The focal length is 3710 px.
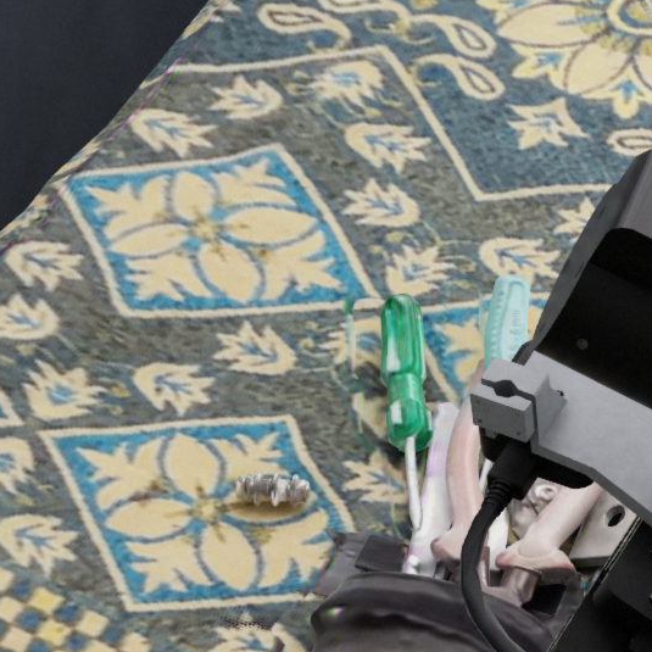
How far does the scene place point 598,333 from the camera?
1099 mm

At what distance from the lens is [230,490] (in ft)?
5.813

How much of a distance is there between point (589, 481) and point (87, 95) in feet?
4.900

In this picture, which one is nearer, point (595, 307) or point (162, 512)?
point (595, 307)

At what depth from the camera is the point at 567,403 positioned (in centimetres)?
119.7

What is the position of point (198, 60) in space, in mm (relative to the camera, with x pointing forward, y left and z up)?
(2018, 69, 144)

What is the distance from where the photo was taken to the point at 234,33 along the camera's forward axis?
203.1 centimetres

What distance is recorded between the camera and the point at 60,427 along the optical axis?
181.9 cm

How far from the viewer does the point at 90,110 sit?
267.4 cm

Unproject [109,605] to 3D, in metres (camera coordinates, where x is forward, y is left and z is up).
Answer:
(1.728, 0.101, -0.130)

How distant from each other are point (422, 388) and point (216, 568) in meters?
0.138

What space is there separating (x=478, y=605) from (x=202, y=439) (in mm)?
654

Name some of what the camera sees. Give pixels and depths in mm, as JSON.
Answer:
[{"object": "green screwdriver", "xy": [406, 366], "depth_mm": 1787}]

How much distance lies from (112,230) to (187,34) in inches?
6.70

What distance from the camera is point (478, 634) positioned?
1.640m

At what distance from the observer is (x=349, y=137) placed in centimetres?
194.9
